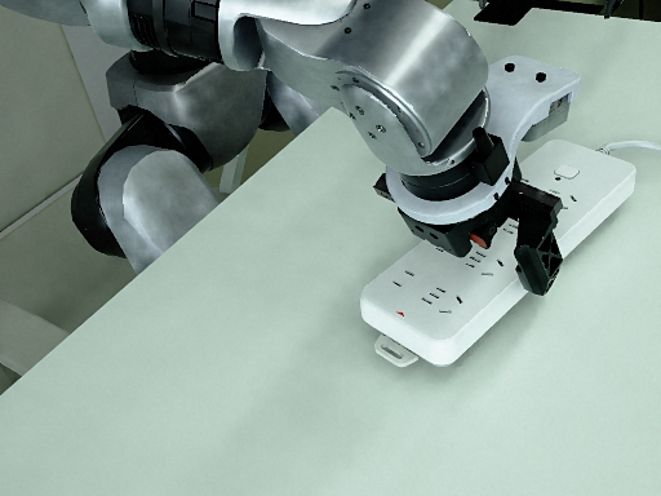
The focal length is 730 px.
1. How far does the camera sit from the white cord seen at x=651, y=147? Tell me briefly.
About 530 millimeters.
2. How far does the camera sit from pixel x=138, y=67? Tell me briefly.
About 659 millimeters.
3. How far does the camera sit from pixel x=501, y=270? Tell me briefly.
About 432 millimeters.
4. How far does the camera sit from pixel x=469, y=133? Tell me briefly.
About 334 millimeters.
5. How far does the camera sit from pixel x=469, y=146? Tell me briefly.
About 332 millimeters.
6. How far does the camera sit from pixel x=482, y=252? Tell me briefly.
About 446 millimeters.
